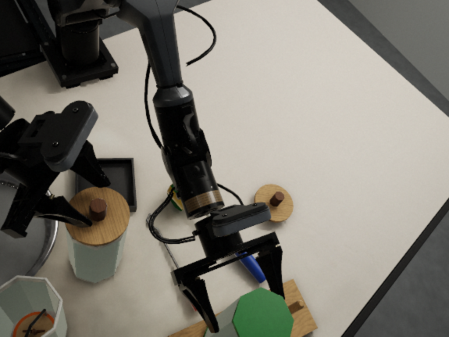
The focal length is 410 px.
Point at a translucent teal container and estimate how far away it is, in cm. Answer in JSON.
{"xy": [81, 259], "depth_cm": 58.7}
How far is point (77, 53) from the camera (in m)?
0.820
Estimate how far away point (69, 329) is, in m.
0.631
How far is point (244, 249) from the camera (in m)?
0.593
